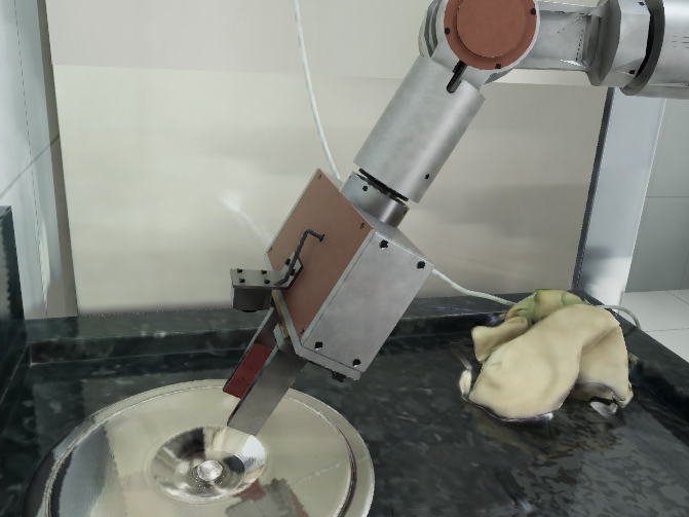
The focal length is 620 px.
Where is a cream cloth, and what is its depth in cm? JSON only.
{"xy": [524, 373], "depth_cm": 53.1}
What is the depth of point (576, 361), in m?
0.529
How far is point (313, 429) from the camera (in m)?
0.484
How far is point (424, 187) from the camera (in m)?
0.394
